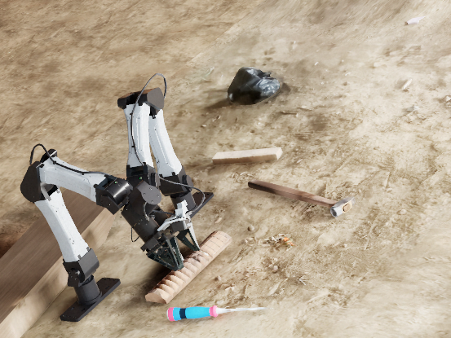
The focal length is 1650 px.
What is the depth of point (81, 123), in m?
5.682
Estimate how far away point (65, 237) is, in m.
4.385
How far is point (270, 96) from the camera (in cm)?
534.3
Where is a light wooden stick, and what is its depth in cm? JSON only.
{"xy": [271, 152], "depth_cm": 491.8}
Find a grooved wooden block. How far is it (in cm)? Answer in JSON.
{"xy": [192, 269], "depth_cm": 444.4}
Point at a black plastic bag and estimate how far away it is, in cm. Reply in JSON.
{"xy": [249, 81], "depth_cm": 535.0}
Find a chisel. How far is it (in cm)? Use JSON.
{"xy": [192, 312], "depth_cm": 420.1}
